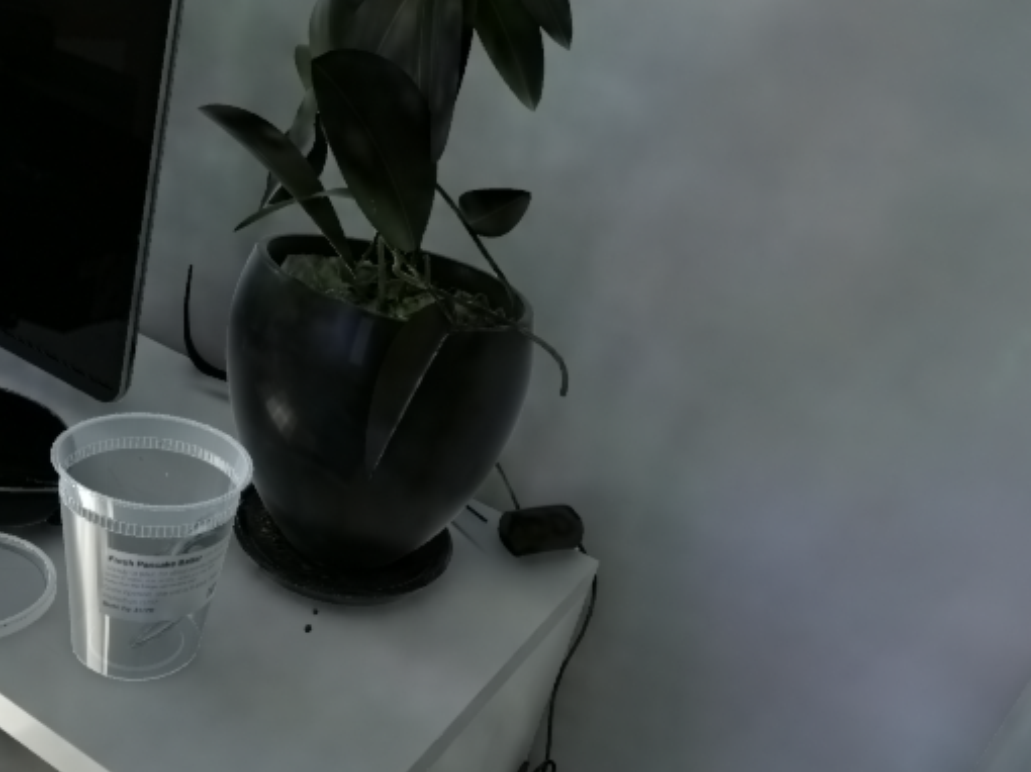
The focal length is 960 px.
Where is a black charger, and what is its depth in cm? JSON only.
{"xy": [526, 522], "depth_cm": 85.0}
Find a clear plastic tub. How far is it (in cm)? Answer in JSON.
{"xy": [120, 566], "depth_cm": 55.4}
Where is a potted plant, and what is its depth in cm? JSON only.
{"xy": [372, 417], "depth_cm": 58.2}
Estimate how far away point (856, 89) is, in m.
0.743
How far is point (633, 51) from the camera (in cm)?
80.7
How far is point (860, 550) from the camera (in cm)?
84.5
